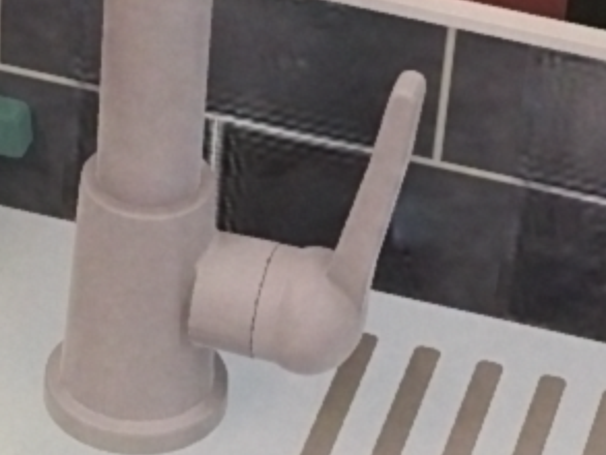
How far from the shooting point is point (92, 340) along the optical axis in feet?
3.067

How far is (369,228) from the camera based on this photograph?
2.969 ft

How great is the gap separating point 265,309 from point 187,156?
45 millimetres

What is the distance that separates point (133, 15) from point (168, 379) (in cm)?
11.0

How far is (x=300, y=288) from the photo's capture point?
0.917m

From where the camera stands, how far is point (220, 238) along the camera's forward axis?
93.0 centimetres

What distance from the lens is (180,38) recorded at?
0.882 meters

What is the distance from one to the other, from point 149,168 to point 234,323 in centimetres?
4.8

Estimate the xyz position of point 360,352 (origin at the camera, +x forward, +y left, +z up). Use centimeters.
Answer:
(98.6, -1.6, -3.4)

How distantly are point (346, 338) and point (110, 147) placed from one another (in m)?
0.078

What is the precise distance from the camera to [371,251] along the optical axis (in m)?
0.909

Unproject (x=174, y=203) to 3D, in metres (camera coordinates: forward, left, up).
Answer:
(0.913, 0.032, 0.006)

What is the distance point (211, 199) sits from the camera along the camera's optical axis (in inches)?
36.22

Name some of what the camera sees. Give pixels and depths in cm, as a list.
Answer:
- tap lever (309, 313): 91.6 cm
- tap spout (135, 156): 90.2 cm

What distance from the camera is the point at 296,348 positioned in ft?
3.016
